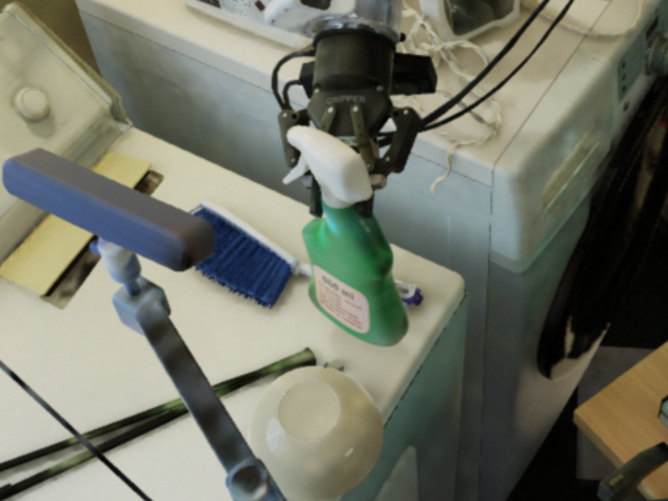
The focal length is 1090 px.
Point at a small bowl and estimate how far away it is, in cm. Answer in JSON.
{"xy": [307, 446], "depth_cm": 104.8}
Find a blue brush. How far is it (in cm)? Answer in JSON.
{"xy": [239, 261], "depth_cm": 124.6}
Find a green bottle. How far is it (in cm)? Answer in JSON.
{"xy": [340, 293], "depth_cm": 110.9}
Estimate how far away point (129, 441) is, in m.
1.141
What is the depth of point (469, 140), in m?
1.272
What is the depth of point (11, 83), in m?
1.328
